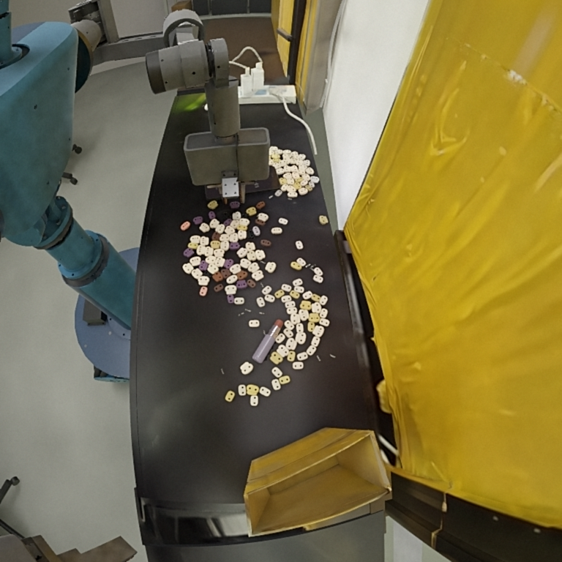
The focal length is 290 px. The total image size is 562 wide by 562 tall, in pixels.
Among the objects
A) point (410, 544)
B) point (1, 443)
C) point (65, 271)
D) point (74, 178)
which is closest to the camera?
point (410, 544)

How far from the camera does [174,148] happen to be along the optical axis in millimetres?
650

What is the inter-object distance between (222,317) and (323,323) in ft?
0.561

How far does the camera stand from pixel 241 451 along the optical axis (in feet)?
1.293

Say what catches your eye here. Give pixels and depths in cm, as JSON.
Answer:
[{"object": "yellow cardboard box", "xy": [353, 481], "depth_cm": 29.9}]

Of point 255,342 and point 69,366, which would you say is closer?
point 255,342

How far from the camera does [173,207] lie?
1.877 feet

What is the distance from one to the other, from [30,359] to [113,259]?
1077 mm

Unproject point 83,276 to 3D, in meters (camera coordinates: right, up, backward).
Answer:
(-0.473, 0.011, -0.578)

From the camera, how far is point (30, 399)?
0.984 m

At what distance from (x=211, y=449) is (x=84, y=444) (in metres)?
1.065

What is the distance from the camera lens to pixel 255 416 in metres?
0.419

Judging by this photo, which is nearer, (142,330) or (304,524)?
(304,524)

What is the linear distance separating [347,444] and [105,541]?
4.666 feet

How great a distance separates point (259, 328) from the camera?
479mm

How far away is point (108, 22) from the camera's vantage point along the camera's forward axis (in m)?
0.375

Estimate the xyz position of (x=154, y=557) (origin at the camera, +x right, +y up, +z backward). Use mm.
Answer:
(-216, -474, -296)

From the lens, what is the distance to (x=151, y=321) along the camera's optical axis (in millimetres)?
471
